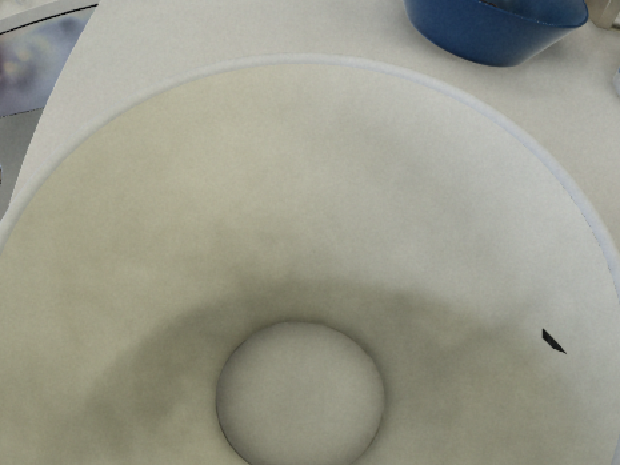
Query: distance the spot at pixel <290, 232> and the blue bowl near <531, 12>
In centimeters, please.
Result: In the real scene, the spot at pixel <290, 232> and the blue bowl near <531, 12> are separated by 33.7 centimetres, point to point.
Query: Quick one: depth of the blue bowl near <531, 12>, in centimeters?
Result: In this image, the depth of the blue bowl near <531, 12> is roughly 26.7 centimetres.
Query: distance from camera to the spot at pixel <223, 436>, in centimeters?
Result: By my estimate, the spot at pixel <223, 436> is 11.7 centimetres from the camera.
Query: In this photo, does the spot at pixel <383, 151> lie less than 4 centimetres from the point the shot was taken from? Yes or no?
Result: No
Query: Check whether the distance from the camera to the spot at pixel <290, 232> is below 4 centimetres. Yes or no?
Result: No
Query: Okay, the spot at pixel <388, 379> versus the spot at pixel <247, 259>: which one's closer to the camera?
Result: Comparing the spot at pixel <388, 379> and the spot at pixel <247, 259>, the smaller distance from the camera belongs to the spot at pixel <247, 259>.
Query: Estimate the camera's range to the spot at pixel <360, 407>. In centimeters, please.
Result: The range from the camera to the spot at pixel <360, 407> is 12.5 centimetres.
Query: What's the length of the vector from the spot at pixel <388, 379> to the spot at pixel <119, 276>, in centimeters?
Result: The segment joining the spot at pixel <388, 379> and the spot at pixel <119, 276> has a length of 9.6 centimetres.
